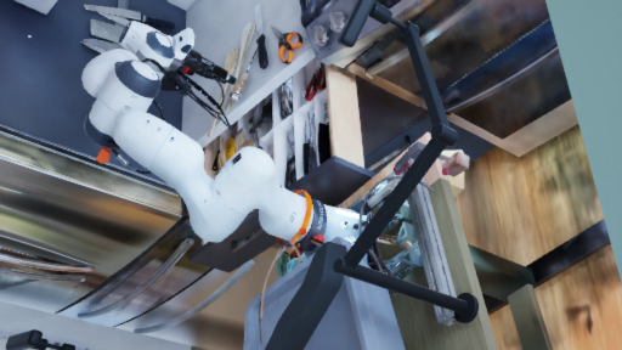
[request] Camera-to-spot at pixel (391, 344) range in m? A rough figure will do.
[reply] 1.7 m
[request] So how far away from us is the spot at pixel (33, 321) in this picture in m? A rough figure will do.
[reply] 3.6 m
[request] Given the spot at pixel (583, 216) and the spot at pixel (338, 209), return the one closer to the camera.
[reply] the spot at pixel (338, 209)
